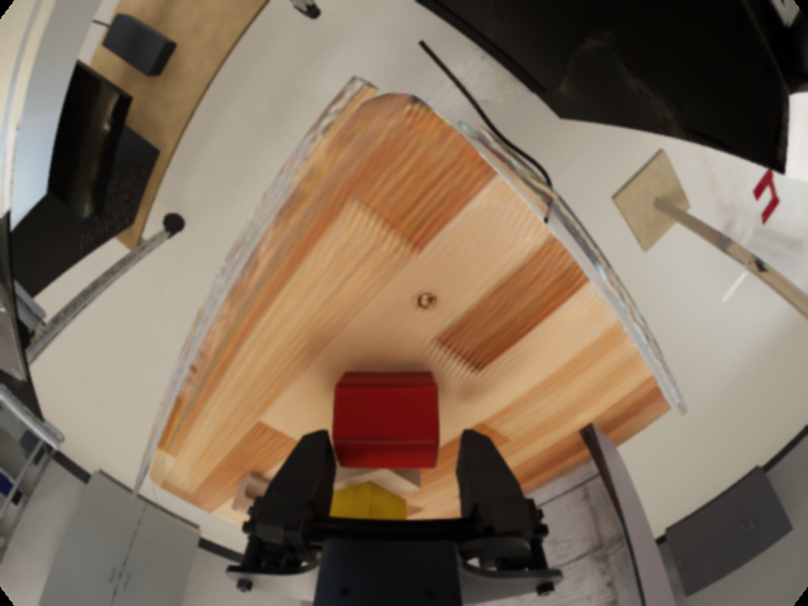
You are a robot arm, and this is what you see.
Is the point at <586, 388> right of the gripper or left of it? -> The answer is right.
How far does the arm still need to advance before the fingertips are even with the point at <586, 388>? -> It's 32 millimeters.
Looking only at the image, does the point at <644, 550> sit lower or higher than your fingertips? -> The point at <644, 550> is lower in the image.
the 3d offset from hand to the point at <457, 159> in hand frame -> Roughly 20 millimeters to the right, 109 millimeters up and 13 millimeters forward.
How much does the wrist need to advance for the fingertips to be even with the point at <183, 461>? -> 48 millimeters.
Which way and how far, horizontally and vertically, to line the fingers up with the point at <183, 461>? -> Just 173 millimeters to the left and 92 millimeters down.
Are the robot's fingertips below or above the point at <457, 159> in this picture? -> The robot's fingertips appear below the point at <457, 159> in the picture.
